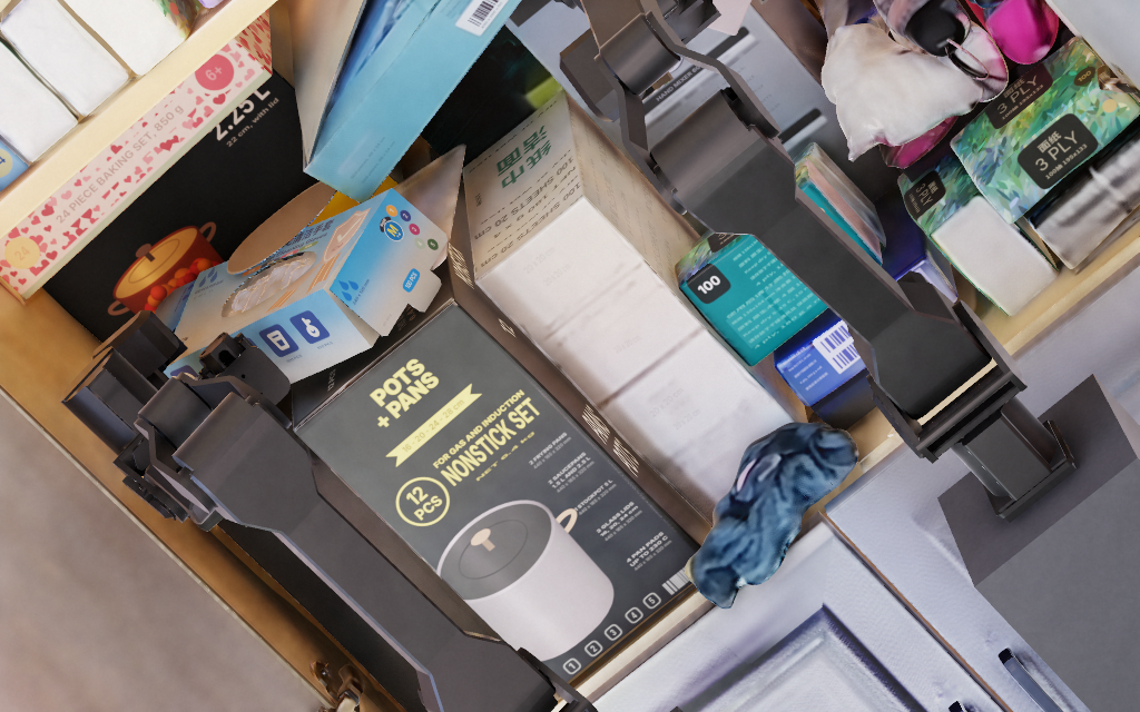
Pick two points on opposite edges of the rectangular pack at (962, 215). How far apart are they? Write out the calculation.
Actual span ≈ 14.0 cm
Edges: (921, 174), (1039, 292)
Span in the image = √((1039 − 921)² + (292 − 174)²) = 167 px
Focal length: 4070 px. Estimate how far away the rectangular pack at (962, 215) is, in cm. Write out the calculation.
Depth = focal length × actual span / span in the image = 4070 × 14.0 / 167 = 341.2 cm
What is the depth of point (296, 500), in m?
2.760
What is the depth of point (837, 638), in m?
3.254
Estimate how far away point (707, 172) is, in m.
2.564
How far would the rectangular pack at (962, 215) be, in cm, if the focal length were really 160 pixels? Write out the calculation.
Depth = focal length × actual span / span in the image = 160 × 14.0 / 167 = 13.4 cm
